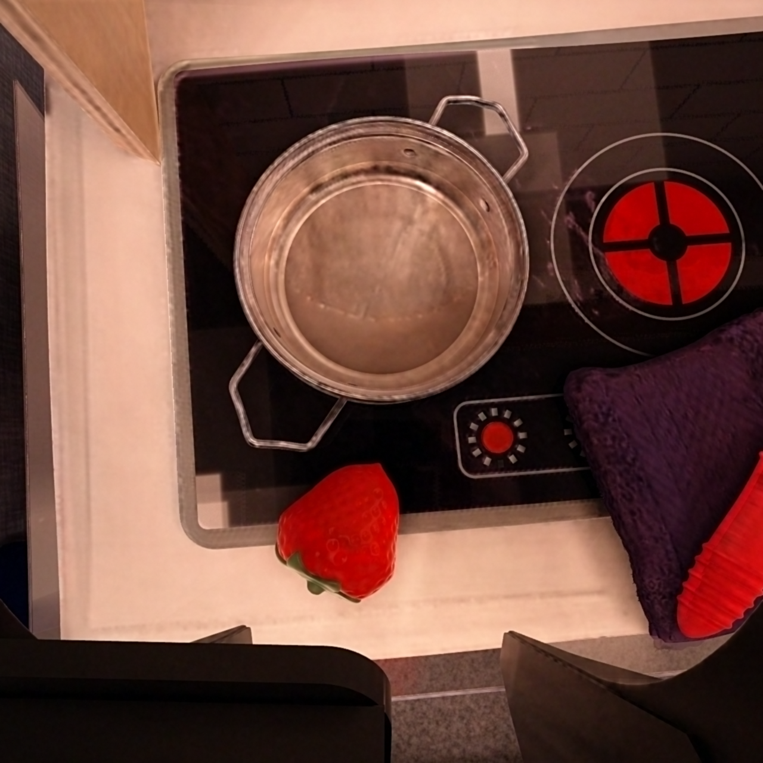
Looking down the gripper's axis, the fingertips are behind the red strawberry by 2.5 cm.
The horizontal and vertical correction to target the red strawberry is 1.5 cm left and 0.8 cm up.
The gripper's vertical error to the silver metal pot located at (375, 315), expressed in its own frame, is 6.0 cm up.
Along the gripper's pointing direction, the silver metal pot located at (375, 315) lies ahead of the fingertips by 9.9 cm.
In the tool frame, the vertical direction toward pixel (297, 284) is up.
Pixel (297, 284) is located 13.1 cm from the end effector's fingertips.
